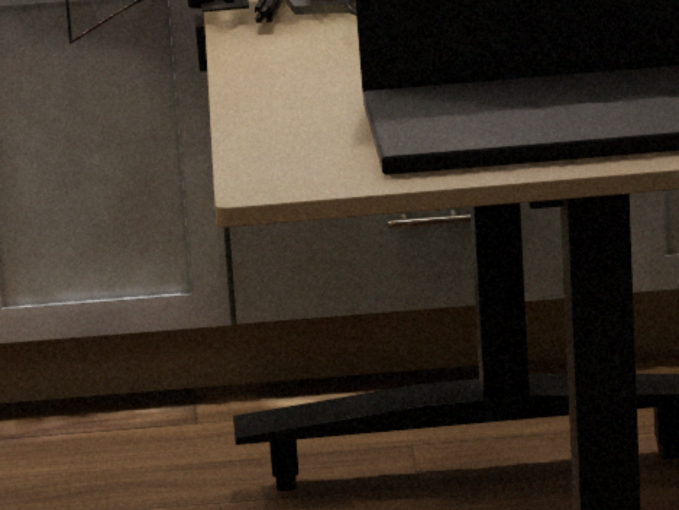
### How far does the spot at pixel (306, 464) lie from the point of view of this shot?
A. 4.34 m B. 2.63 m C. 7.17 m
A

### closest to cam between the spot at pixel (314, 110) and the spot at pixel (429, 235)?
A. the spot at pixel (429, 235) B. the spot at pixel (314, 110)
B

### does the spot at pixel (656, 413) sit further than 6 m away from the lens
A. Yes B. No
B

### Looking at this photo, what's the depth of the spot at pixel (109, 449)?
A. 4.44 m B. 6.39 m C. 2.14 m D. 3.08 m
A

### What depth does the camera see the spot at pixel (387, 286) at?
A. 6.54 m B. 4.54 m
B

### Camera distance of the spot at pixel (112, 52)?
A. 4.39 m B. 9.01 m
A

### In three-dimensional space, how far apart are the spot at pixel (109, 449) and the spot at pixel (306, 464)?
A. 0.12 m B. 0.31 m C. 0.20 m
B

